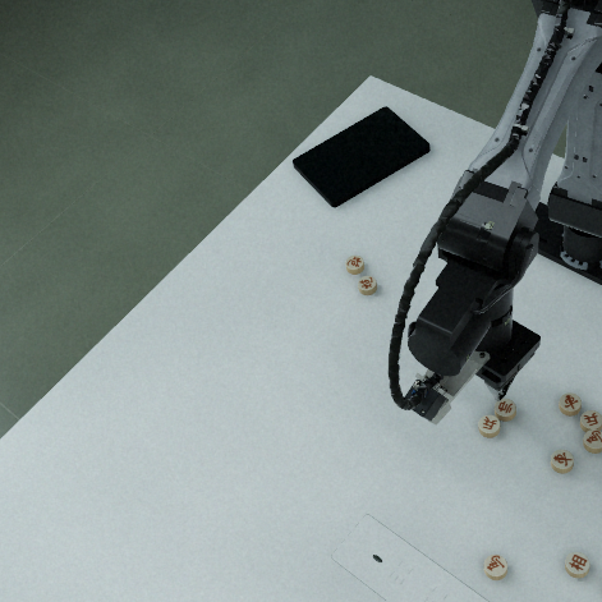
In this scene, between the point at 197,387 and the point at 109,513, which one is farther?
the point at 197,387

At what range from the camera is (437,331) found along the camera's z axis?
898 mm

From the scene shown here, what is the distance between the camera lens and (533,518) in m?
1.09

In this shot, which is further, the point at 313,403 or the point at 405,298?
the point at 313,403

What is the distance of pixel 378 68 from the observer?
2.69m

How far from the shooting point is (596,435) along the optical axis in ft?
3.69

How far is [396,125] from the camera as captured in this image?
1.47 meters

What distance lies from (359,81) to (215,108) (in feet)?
1.31

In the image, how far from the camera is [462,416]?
1.18 metres

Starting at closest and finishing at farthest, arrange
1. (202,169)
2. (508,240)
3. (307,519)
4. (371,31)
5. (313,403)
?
(508,240) → (307,519) → (313,403) → (202,169) → (371,31)

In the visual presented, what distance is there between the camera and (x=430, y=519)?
1109mm

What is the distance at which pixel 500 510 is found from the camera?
1.10m

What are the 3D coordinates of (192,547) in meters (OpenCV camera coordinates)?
(-0.125, 0.285, 1.135)

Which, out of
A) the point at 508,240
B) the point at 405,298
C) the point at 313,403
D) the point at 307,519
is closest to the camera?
the point at 405,298

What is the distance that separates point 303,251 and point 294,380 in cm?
21.0

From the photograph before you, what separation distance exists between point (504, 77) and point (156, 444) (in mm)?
1708

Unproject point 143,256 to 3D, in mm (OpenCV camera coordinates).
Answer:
(-387, -110, 2424)

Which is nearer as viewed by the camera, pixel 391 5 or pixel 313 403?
pixel 313 403

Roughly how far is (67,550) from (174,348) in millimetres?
298

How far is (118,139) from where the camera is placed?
2.70 metres

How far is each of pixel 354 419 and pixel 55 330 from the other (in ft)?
4.28

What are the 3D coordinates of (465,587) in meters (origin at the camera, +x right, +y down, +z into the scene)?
(0.175, 0.304, 1.056)

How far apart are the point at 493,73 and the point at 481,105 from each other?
0.12 m
